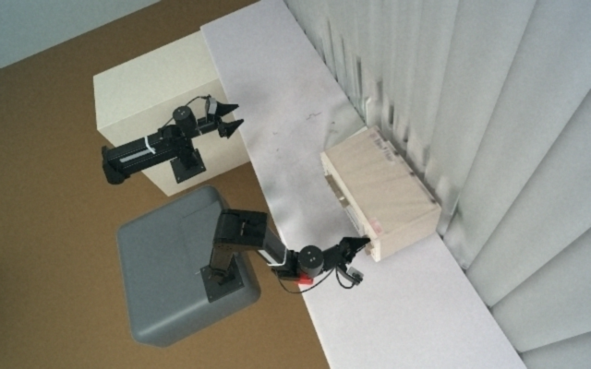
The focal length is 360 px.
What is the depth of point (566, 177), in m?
0.537
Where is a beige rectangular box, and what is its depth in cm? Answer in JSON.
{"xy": [392, 213], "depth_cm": 101.5}
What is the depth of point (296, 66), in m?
1.697
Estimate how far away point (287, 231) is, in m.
1.280
